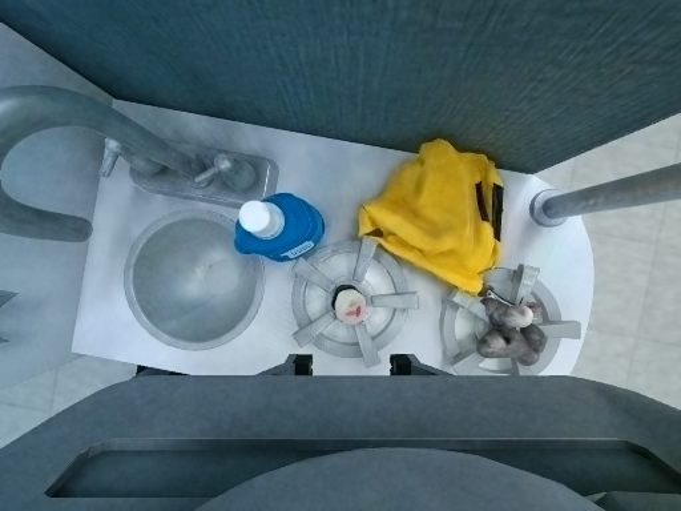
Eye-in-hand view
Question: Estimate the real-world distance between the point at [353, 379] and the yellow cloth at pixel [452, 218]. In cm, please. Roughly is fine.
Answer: approx 17 centimetres

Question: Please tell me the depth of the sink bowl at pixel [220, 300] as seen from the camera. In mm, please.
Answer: It's roughly 320 millimetres from the lens.

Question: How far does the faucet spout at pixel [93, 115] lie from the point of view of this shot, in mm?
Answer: Maybe 135 millimetres.

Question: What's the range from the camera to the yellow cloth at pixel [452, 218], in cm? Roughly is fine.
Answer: The depth is 21 centimetres.

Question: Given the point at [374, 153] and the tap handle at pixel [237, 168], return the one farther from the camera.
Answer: It would be the point at [374, 153].

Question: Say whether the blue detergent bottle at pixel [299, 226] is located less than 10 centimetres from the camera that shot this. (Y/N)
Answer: N

